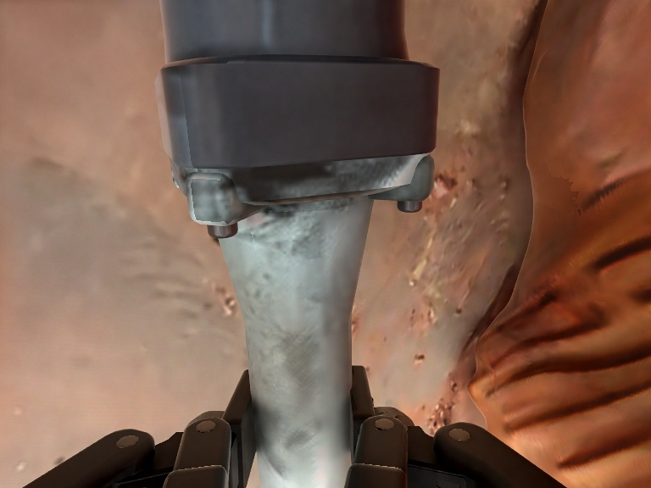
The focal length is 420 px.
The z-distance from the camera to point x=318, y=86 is 0.081 m.
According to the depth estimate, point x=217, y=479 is 0.084 m from the camera.
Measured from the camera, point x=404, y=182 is 0.097 m away.
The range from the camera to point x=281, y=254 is 0.101 m.
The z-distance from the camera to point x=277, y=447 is 0.127 m.
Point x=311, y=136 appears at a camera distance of 0.083 m.
